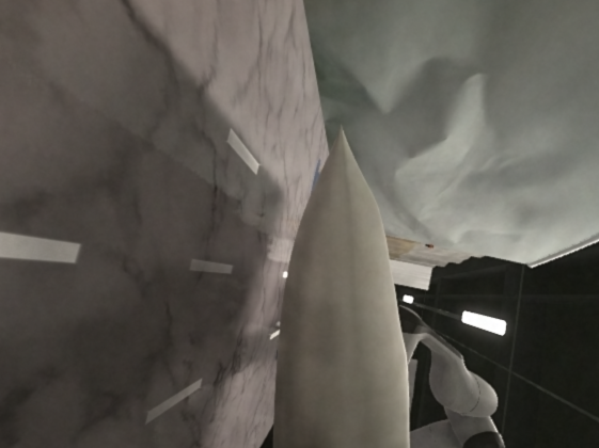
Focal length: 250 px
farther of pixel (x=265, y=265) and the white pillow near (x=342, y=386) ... pixel (x=265, y=265)
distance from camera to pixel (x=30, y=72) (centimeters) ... 11.2
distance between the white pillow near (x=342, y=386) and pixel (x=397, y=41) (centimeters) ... 67.8
